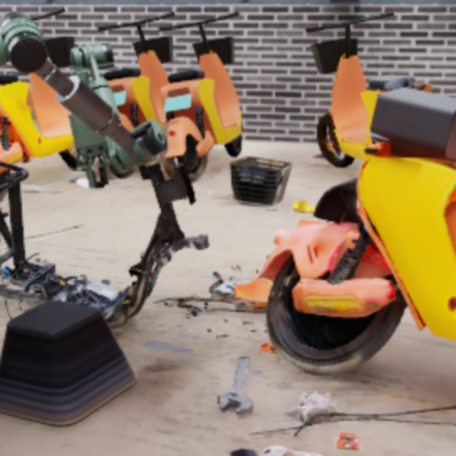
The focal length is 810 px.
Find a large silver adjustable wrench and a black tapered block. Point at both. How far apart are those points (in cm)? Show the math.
Large silver adjustable wrench: pixel (233, 396), depth ≈ 206.7 cm
Black tapered block: pixel (52, 351), depth ≈ 194.2 cm
Difference across the image ≈ 46.0 cm
Depth difference = 206.7 − 194.2 = 12.5 cm
Distance = √(difference across the image² + depth difference²) = √(46.0² + 12.5²) = 47.7 cm
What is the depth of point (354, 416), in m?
2.005
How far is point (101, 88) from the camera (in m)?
2.065
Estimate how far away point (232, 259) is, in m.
3.382
